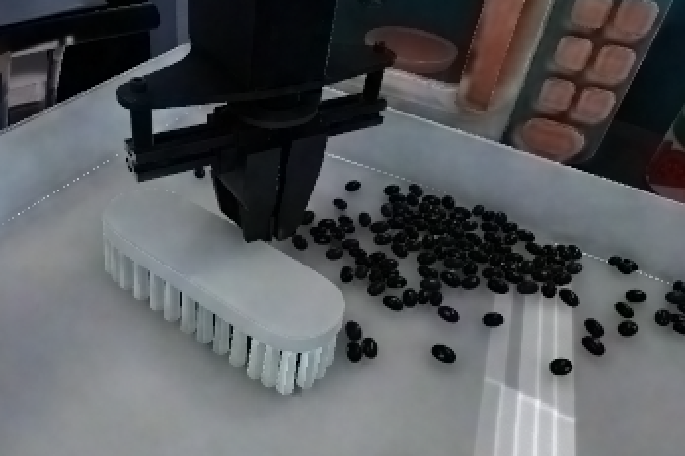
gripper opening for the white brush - 40 mm.
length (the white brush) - 102 mm.
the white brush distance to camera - 205 mm.
